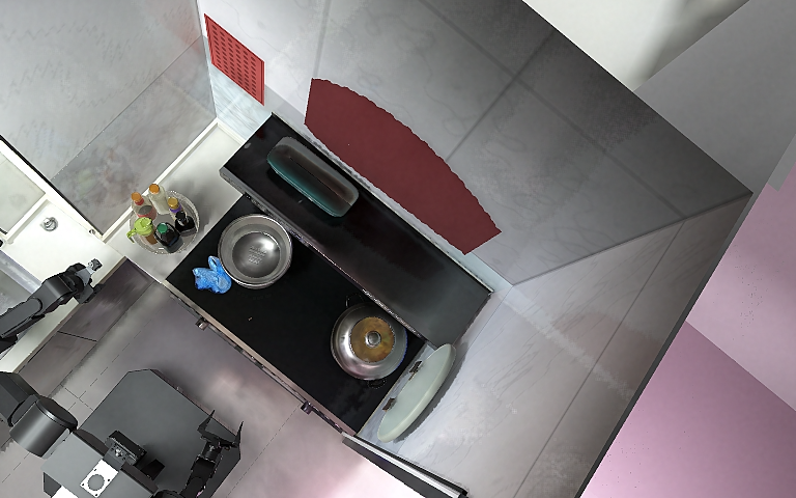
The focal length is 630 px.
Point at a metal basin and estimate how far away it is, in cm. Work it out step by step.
Pixel: (261, 264)
Edges: (229, 224), (281, 276)
Span in pixels = sqrt((281 - 229)**2 + (276 - 224)**2) = 74 px
Physical span ~ 25.8 cm
Depth = focal length * physical span / span in pixels = 630 * 25.8 / 74 = 219.6 cm
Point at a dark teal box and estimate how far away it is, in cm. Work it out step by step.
Pixel: (301, 165)
Edges: (274, 147), (351, 207)
Span in pixels = sqrt((351 - 274)**2 + (207 - 147)**2) = 98 px
Physical span ~ 28.9 cm
Depth = focal length * physical span / span in pixels = 630 * 28.9 / 98 = 185.8 cm
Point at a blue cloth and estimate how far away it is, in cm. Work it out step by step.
Pixel: (211, 280)
Edges: (203, 267), (220, 293)
Span in pixels = sqrt((220 - 203)**2 + (293 - 267)**2) = 31 px
Physical span ~ 11.2 cm
Depth = focal length * physical span / span in pixels = 630 * 11.2 / 31 = 227.6 cm
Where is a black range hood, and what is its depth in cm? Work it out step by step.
Pixel: (374, 246)
Edges: (244, 144), (466, 324)
Span in pixels = sqrt((466 - 244)**2 + (324 - 144)**2) = 286 px
Physical span ~ 88.6 cm
Depth = focal length * physical span / span in pixels = 630 * 88.6 / 286 = 195.2 cm
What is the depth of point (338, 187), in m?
1.908
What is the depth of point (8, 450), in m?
2.765
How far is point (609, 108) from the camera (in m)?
1.009
